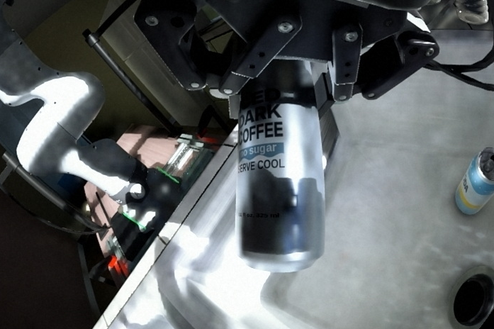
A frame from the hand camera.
Image-frame vertical shift to point the fingers at the blue drink can located at (468,194): down
gripper approach offset of the blue drink can located at (468,194) (m): 0.043
the blue drink can located at (468,194) lateral offset from jaws (m): right: 0.324
